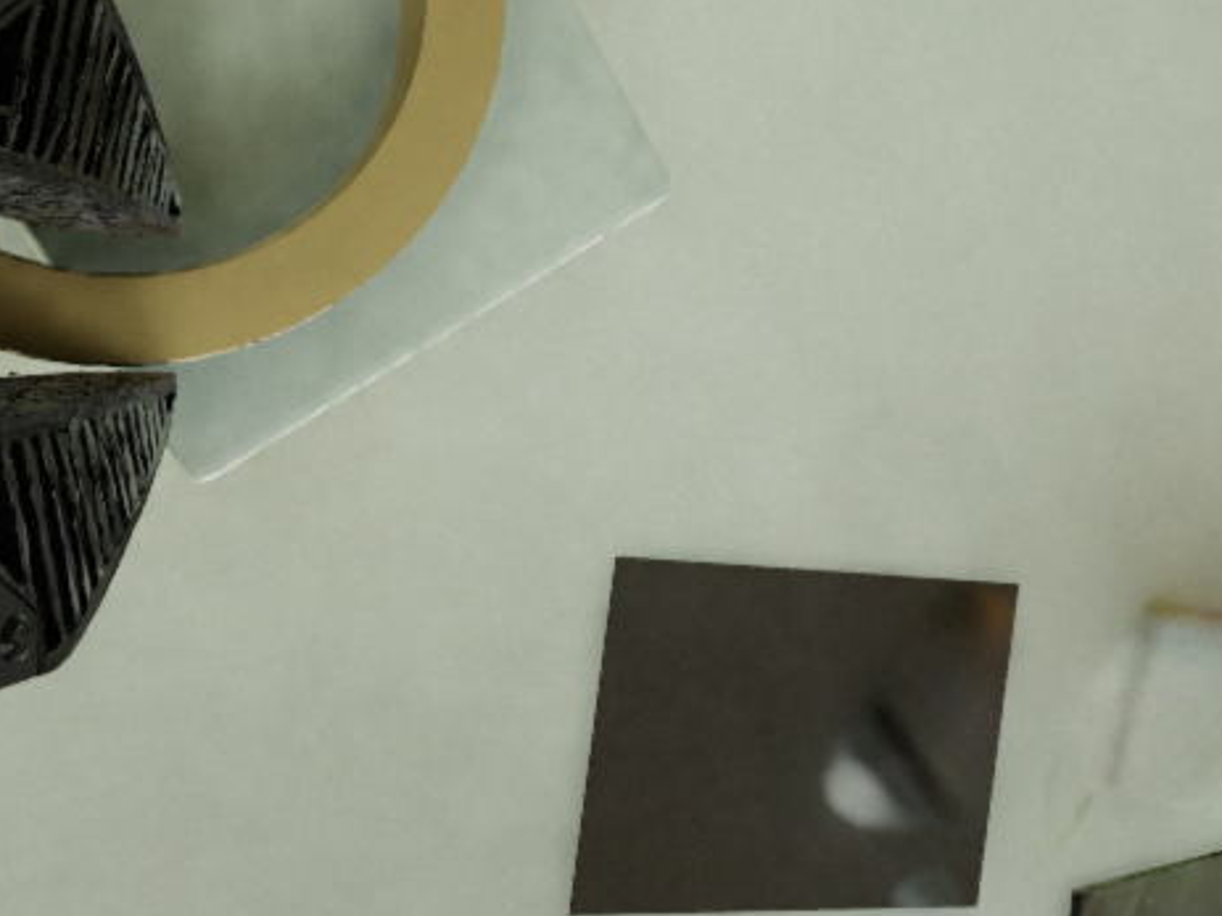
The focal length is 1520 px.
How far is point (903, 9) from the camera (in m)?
0.366
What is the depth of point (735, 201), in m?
0.352
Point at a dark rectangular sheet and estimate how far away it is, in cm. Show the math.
Location: (769, 671)
Edges: (783, 910), (806, 570)
Size in the image = sqrt((806 - 783)**2 + (910 - 570)**2) = 341 px
Real size ~ 8.2 cm
Depth = focal length * real size / size in the image = 1520 * 8.2 / 341 = 36.6 cm
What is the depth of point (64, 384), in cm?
17.5
